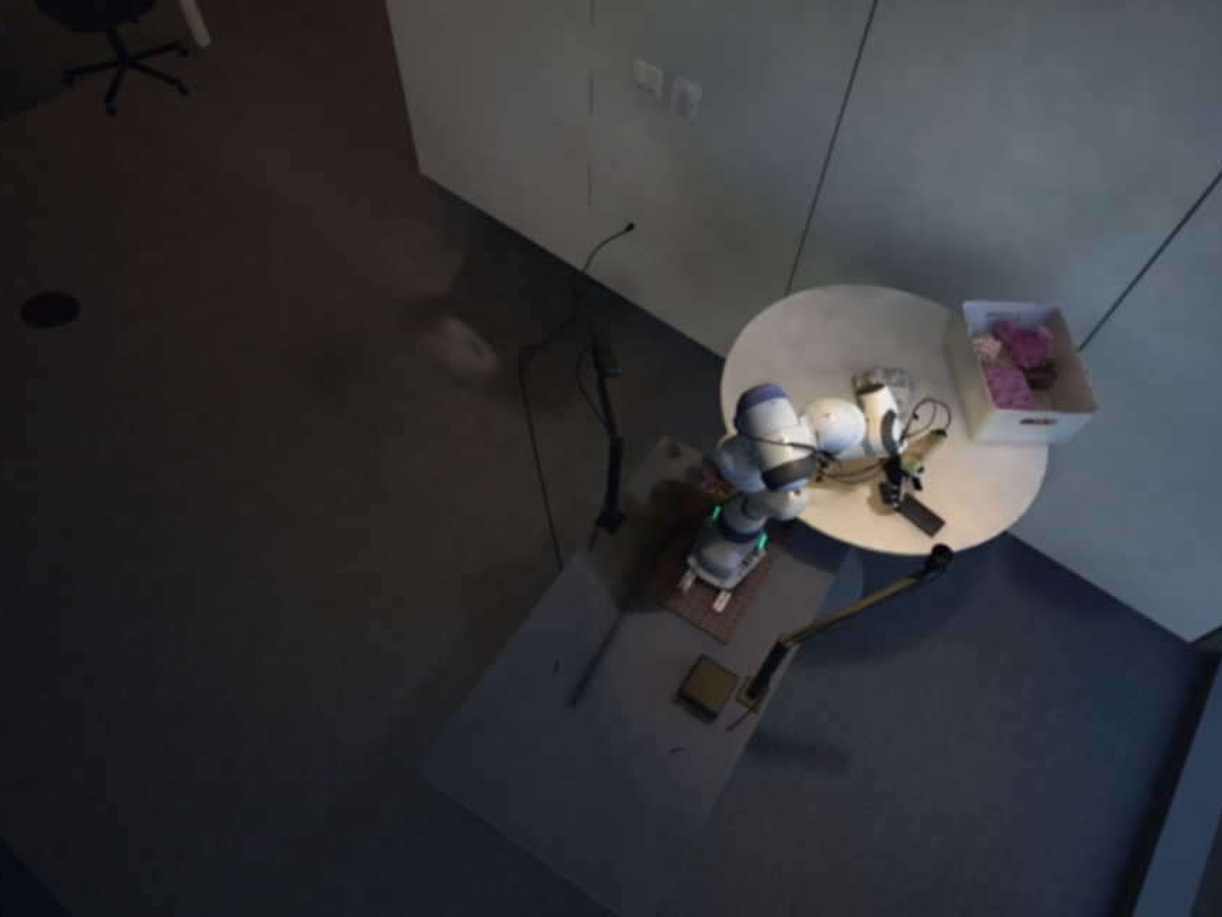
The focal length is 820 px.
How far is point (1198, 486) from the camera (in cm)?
265.2
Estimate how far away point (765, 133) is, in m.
2.742
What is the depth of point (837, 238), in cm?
285.9
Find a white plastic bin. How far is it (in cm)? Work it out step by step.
Pixel: (982, 413)
Edge pixels: (1001, 302), (1039, 442)
Apparent span = sqrt((1039 - 1001)**2 + (442 - 302)**2) = 145 px
Physical span ~ 41.5 cm
Distance = focal length * physical span / apparent span = 820 * 41.5 / 145 = 234.7 cm
